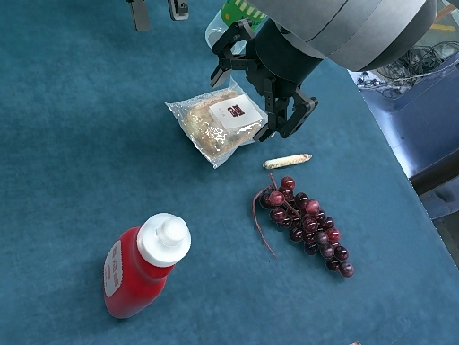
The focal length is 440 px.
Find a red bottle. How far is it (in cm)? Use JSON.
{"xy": [121, 293], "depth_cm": 39.9}
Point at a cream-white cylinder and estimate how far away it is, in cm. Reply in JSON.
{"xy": [297, 158], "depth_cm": 66.6}
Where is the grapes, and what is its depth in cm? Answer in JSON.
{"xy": [327, 244], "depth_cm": 57.8}
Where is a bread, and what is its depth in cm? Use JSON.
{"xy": [220, 111], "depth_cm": 58.6}
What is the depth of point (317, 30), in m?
0.322
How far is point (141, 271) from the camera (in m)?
0.370
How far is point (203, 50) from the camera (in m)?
0.701
